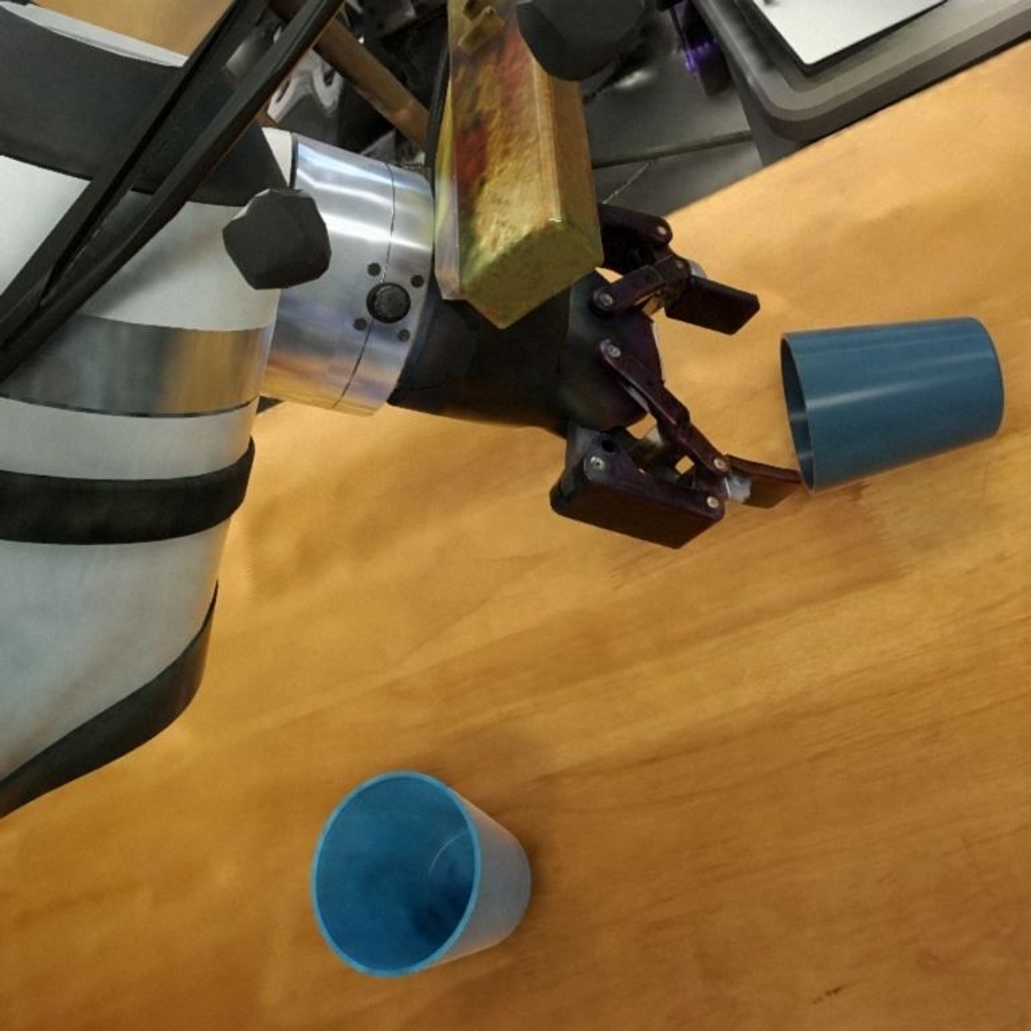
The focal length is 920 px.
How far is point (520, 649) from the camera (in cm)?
48.5
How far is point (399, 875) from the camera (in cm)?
43.2
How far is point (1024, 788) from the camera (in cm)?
37.2
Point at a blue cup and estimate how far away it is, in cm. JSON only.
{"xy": [449, 886], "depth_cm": 44.6}
